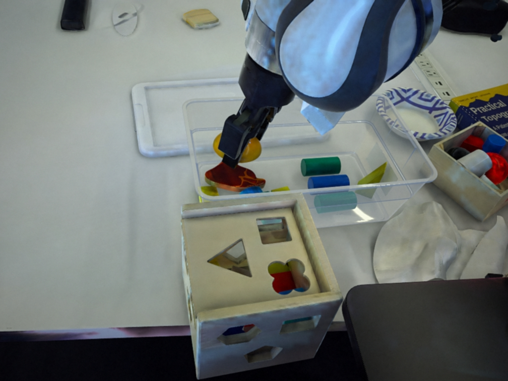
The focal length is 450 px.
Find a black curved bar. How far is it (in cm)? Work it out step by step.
Position in the image: (72, 19)
Endpoints: (62, 13), (86, 16)
Span in pixels = sqrt((86 - 62)^2 + (16 - 13)^2) = 24 px
Real span: about 5.1 cm
Distance from the camera = focal length * real span / span in pixels = 450 * 5.1 / 24 = 95.6 cm
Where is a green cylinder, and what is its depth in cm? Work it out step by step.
Position in the image: (334, 163)
Endpoints: (300, 167), (340, 165)
Span in pixels = sqrt((340 - 300)^2 + (167 - 165)^2) = 40 px
Real span: about 6.5 cm
Distance from the camera = focal length * real span / span in pixels = 450 * 6.5 / 40 = 73.1 cm
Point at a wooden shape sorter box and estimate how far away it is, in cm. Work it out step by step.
Position in the image: (299, 246)
Endpoints: (250, 197), (273, 365)
Span in pixels = sqrt((273 - 250)^2 + (365 - 197)^2) = 170 px
Real span: about 19.3 cm
Distance from the camera = focal length * real span / span in pixels = 450 * 19.3 / 170 = 51.1 cm
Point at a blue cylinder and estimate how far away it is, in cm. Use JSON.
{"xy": [492, 145], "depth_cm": 75.8}
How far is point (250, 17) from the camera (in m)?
0.500
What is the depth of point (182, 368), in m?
1.252
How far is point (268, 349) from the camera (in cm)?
52.5
